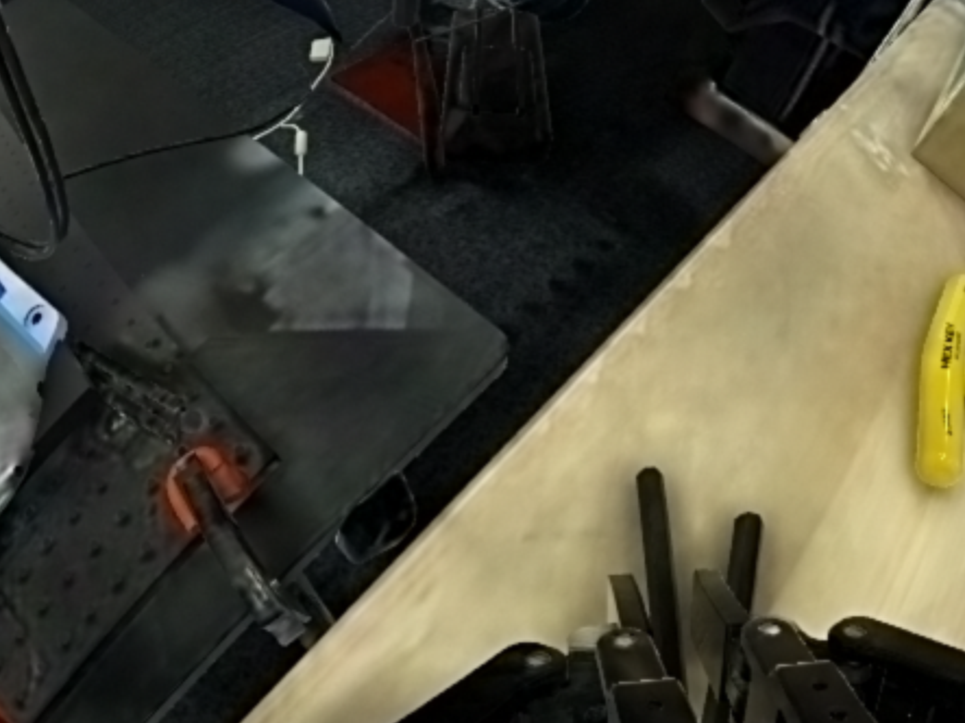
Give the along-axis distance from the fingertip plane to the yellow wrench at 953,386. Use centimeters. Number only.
6.5
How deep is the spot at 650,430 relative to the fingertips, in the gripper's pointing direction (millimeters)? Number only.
57
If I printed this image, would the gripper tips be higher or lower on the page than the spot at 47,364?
lower
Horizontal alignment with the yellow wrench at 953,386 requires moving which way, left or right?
right
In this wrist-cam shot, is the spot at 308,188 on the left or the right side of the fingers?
left
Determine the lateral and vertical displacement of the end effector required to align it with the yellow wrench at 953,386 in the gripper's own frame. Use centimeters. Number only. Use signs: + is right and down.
14.4, -5.7
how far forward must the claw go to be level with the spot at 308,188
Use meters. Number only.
0.251
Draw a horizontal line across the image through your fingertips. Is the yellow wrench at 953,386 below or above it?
above
